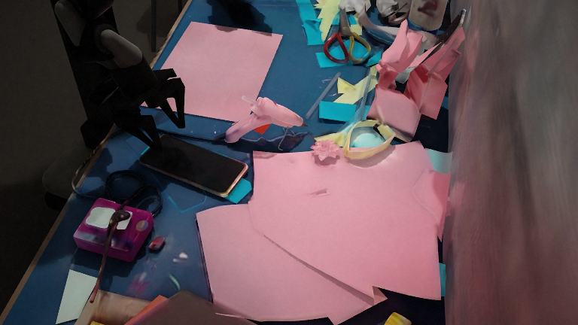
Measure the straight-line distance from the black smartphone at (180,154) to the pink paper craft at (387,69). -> 39.1 cm
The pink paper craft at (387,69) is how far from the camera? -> 97.7 cm
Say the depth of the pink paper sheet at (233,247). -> 80.5 cm
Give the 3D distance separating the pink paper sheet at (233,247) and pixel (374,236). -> 20.6 cm
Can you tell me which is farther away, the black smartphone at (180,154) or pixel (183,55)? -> pixel (183,55)
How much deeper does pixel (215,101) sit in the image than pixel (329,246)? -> 24.5 cm
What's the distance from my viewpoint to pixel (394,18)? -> 124.7 cm
